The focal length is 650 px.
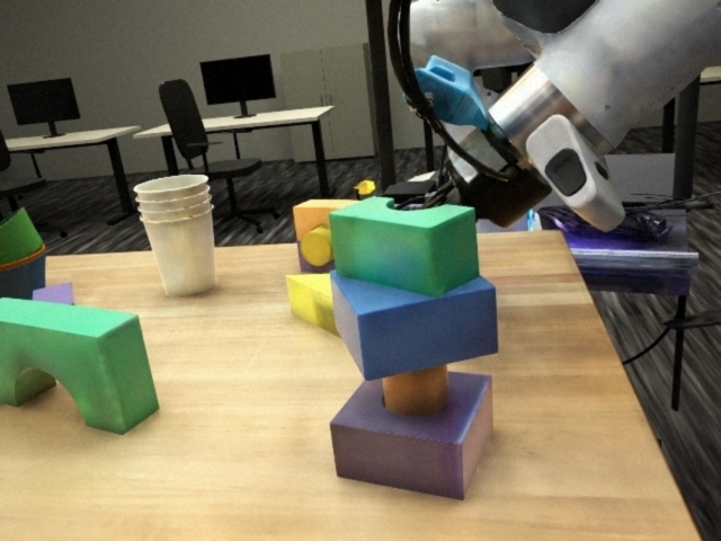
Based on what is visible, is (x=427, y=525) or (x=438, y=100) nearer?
(x=427, y=525)

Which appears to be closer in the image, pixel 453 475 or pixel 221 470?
pixel 453 475

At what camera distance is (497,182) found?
1.576 feet

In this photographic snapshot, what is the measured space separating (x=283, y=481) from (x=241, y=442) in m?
0.056

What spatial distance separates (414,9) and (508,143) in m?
0.560

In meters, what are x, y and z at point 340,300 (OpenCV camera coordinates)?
(-0.011, 0.017, 0.364)

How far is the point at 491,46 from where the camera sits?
940 mm

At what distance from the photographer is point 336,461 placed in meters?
0.381

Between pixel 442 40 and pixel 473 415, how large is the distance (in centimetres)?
71.1

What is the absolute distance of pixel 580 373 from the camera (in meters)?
0.470

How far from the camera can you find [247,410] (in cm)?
46.9

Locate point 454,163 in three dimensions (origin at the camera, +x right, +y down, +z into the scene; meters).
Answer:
(0.072, -0.081, 0.498)

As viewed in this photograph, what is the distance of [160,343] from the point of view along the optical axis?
0.599 meters

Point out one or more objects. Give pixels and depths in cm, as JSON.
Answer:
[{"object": "blue block", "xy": [390, 318], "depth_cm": 32.7}, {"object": "purple block", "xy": [436, 470], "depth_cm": 35.4}, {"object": "white cup", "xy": [192, 182], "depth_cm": 72.9}, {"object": "small green arch block", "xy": [399, 239], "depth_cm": 33.5}, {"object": "large green arch block", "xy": [105, 363], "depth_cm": 43.8}, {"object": "green bowl", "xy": [17, 240], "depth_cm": 70.6}]

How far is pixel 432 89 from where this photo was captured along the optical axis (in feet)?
1.396

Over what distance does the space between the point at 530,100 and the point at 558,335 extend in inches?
7.52

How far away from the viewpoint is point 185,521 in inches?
14.29

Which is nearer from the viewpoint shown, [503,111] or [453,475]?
[453,475]
